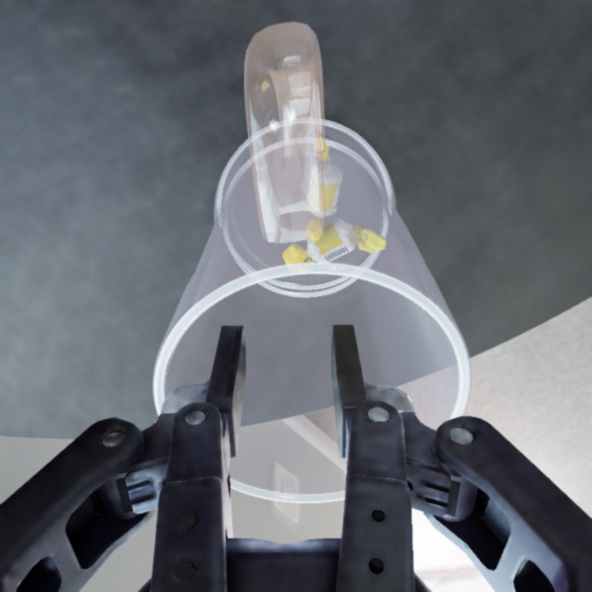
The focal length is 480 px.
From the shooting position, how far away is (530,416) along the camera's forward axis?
53.17 inches

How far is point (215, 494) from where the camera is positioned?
9.0 centimetres

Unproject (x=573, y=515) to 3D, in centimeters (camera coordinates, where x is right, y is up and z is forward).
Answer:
(5.2, -4.1, 9.1)

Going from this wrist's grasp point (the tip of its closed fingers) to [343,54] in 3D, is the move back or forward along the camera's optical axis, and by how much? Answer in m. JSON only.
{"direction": "forward", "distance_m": 0.065}

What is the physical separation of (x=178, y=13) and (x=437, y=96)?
127 millimetres

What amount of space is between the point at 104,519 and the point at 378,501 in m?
0.068

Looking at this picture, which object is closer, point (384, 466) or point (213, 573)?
point (213, 573)

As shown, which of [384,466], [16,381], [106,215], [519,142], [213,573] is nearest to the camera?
[213,573]

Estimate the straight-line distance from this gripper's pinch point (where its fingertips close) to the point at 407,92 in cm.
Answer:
14.8

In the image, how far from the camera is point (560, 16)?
0.216m

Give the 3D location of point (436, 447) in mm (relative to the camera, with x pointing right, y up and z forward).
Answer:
(32, -34, 109)

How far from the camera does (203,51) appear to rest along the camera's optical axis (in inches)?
8.83

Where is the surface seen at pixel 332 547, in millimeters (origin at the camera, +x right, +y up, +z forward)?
(7, -47, 90)

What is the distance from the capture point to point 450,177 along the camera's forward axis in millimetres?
254

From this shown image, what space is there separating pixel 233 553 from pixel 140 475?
0.106ft

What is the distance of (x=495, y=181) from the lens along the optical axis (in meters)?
0.255

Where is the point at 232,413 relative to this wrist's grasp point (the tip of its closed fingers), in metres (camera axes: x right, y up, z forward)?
(-0.014, -0.013, -0.035)

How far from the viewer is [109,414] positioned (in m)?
0.343

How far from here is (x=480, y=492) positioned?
0.117 metres

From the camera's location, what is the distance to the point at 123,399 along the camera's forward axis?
1.100 ft

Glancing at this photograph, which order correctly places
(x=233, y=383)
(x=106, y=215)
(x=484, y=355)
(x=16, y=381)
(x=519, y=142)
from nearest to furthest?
(x=233, y=383) → (x=519, y=142) → (x=106, y=215) → (x=16, y=381) → (x=484, y=355)

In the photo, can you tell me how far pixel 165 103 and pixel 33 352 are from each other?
188 millimetres

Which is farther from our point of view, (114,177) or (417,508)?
(114,177)

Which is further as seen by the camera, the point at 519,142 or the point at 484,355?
the point at 484,355

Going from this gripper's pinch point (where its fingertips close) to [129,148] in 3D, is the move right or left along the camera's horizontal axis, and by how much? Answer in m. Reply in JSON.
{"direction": "left", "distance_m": 0.084}

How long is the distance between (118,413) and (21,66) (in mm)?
224

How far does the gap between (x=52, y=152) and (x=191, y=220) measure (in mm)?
77
